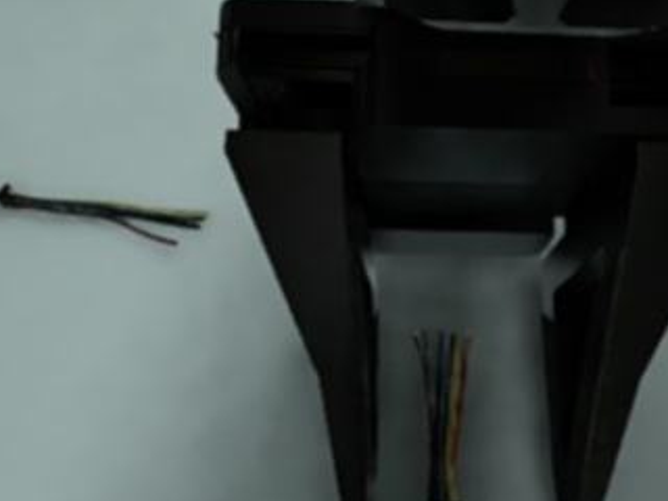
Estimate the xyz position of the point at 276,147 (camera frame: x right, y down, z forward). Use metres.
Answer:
(-0.008, -0.016, 0.094)

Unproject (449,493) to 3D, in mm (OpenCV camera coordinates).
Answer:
(28, 59, 105)

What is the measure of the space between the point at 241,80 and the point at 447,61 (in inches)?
1.53

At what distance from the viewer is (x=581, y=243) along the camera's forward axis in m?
0.11

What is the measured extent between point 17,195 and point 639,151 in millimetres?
221

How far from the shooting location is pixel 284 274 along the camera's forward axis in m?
0.09

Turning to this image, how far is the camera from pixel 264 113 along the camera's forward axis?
4.57 inches

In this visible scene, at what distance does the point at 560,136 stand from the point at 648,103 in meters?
0.03

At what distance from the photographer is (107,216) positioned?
212mm

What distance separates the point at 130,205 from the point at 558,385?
0.17 metres

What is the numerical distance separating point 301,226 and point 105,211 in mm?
144

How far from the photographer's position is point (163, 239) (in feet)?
0.65

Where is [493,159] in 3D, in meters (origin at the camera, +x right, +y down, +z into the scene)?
(0.033, -0.017, 0.097)

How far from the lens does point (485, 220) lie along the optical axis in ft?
0.43

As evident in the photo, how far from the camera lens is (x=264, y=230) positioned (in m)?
0.09

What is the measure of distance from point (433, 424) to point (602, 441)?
4.7 cm

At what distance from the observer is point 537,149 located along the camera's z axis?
0.302 feet

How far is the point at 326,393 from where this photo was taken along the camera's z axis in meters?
0.09
